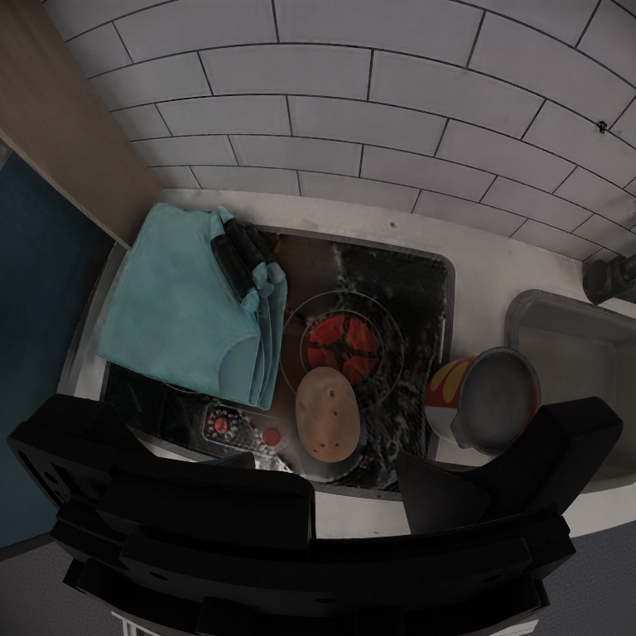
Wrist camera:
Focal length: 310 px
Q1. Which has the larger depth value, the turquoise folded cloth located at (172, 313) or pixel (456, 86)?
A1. I'd go with the turquoise folded cloth located at (172, 313).

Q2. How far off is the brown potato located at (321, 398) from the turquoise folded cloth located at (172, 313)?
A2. Approximately 13 centimetres.

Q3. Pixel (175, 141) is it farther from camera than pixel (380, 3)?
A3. Yes

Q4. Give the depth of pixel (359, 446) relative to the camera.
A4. 21 centimetres.

